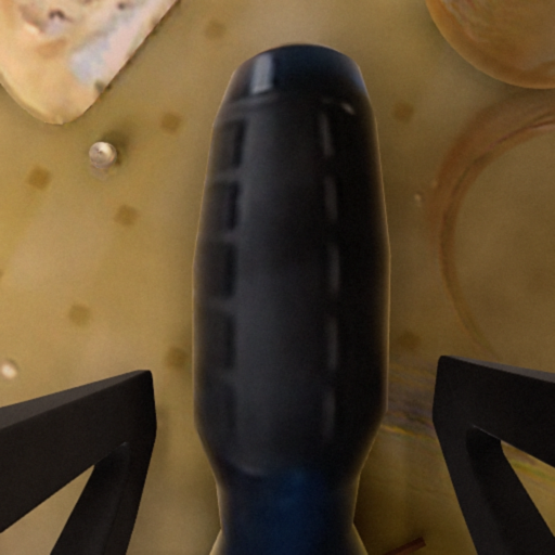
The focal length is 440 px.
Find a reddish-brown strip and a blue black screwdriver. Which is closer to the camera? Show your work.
Reddish-brown strip: at (403, 550), depth ≈ 9.7 cm
Blue black screwdriver: at (313, 311), depth ≈ 6.6 cm
Depths: 6.6 < 9.7
Answer: blue black screwdriver
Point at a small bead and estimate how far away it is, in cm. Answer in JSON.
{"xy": [99, 158], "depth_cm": 10.1}
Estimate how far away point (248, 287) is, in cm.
6.7
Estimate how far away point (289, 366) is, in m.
0.067
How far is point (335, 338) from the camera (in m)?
0.067
